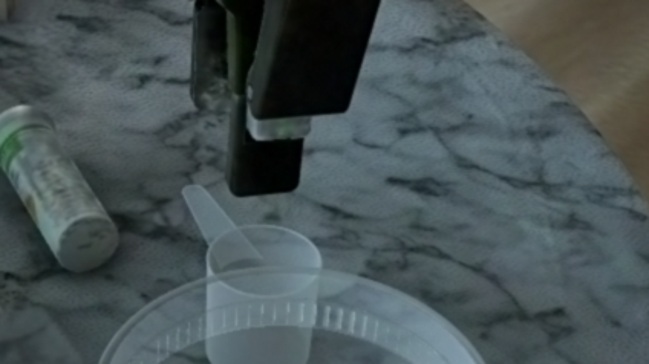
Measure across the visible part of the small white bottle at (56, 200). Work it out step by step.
Physical size ≈ 2.8 cm
Opposite edges: (32, 217), (86, 182)
Apparent size = √((86 − 32)² + (217 − 182)²) = 64 px
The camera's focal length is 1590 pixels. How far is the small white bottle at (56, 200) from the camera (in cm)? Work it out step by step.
Distance = focal length × physical size / apparent size = 1590 × 2.8 / 64 = 69.6 cm
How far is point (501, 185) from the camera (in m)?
0.786
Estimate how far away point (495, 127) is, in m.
0.828
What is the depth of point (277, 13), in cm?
40.0
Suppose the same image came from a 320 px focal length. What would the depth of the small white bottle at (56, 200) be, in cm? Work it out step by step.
Distance = focal length × physical size / apparent size = 320 × 2.8 / 64 = 14.0 cm
